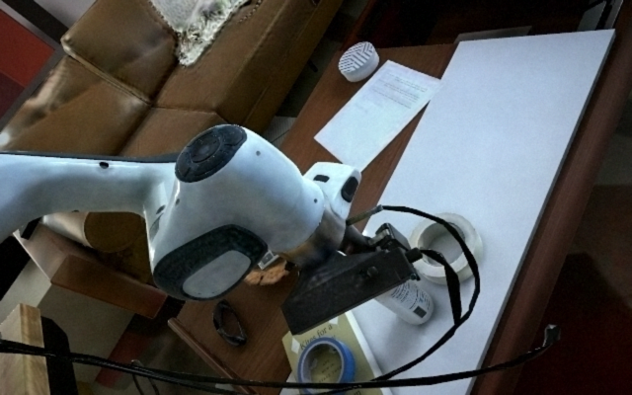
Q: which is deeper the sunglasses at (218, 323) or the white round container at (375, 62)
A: the white round container
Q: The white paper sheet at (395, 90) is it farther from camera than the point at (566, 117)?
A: yep
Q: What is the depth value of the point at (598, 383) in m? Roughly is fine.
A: about 0.82 m
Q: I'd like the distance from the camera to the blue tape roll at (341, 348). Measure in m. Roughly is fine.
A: about 0.66 m
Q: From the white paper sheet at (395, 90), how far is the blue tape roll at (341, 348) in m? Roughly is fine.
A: about 0.61 m
